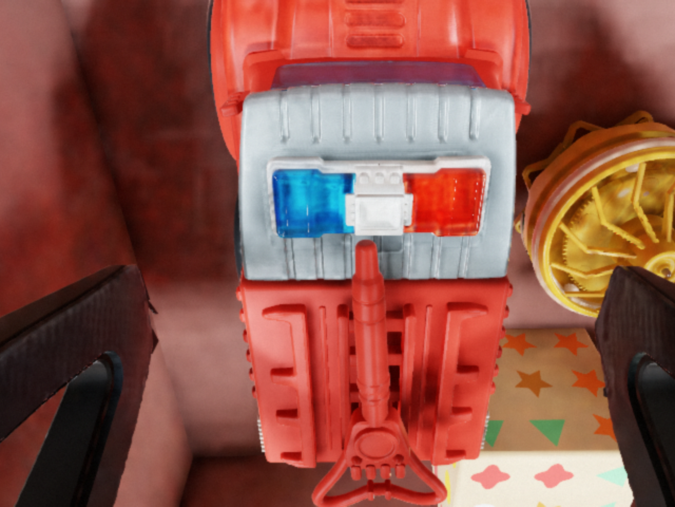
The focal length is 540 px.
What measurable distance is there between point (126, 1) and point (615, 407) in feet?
0.422

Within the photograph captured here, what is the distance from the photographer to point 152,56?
0.131 m

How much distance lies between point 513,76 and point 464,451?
0.071 metres

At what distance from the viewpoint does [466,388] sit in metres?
0.097

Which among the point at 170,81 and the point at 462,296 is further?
the point at 170,81

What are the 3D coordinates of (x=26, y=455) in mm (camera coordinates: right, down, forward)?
(-62, 40, 110)

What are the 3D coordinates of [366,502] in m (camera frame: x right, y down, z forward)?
(0.011, 0.090, 0.194)

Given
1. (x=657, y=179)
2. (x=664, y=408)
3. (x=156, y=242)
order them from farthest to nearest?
1. (x=156, y=242)
2. (x=657, y=179)
3. (x=664, y=408)

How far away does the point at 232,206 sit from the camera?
15.3 cm

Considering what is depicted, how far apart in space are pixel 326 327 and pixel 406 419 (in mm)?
24

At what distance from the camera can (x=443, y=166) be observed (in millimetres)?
70

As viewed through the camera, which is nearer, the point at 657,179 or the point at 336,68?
the point at 336,68

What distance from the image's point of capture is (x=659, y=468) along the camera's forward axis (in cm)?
6.9

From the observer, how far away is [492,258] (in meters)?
0.080

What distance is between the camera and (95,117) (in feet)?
0.458

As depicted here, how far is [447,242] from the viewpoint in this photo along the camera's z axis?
79 mm

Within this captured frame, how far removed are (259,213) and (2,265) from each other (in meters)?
0.058
